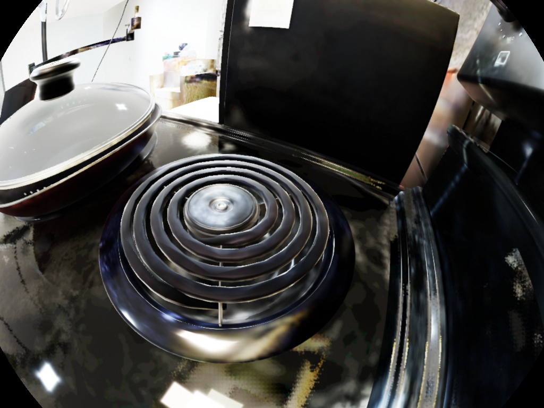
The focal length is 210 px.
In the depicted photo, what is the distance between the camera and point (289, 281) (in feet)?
0.34

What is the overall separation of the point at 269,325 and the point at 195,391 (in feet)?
0.17

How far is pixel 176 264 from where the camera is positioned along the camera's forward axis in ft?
0.34

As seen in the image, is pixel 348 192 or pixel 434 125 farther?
pixel 434 125

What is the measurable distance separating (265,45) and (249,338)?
12.07 inches

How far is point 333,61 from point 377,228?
0.20 meters

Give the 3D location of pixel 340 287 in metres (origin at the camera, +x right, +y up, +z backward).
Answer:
(0.041, -0.050, -0.117)

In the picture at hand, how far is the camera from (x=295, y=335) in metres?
0.09

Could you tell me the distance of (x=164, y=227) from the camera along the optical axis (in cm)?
17.2

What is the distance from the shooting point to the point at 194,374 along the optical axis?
7.2 cm

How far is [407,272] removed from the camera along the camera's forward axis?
126mm

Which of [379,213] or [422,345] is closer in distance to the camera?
[422,345]

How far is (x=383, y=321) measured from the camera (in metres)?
0.10

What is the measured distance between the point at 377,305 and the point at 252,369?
8.4 centimetres

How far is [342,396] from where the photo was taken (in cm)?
7.0

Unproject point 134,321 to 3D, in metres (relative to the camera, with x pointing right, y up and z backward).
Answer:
(-0.072, -0.061, -0.082)

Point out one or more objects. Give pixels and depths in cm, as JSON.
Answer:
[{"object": "frying pan", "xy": [33, 205], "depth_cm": 7.2}, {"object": "stove burner coil", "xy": [205, 215], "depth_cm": 13.3}]

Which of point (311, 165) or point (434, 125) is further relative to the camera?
point (434, 125)
